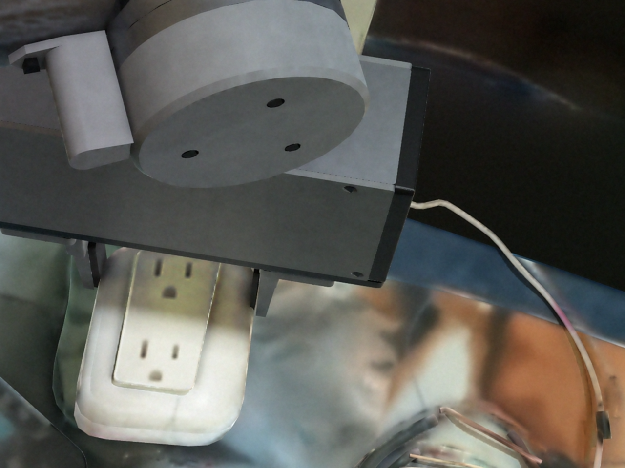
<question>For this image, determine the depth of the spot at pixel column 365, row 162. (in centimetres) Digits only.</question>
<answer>46.7</answer>
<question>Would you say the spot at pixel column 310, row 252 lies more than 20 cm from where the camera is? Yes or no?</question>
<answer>yes</answer>
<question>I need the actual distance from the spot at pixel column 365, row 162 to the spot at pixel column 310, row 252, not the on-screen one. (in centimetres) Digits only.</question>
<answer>6.1</answer>
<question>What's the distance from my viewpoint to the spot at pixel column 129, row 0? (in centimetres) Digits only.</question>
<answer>31.8</answer>
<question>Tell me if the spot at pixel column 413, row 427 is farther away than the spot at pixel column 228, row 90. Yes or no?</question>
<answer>yes</answer>
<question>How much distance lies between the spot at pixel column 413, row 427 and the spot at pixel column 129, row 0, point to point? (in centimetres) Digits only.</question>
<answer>49.2</answer>
